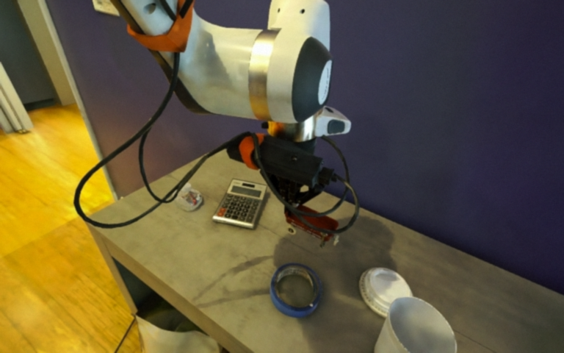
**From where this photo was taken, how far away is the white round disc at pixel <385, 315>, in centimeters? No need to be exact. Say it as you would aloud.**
forty-four centimetres

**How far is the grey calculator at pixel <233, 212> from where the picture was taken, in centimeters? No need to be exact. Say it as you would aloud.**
sixty centimetres

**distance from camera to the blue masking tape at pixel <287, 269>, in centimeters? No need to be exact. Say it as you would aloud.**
forty-eight centimetres

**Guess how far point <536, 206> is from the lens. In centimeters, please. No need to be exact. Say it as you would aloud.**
fifty-one centimetres

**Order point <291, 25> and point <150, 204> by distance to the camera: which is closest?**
point <291, 25>

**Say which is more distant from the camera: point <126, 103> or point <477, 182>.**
point <126, 103>

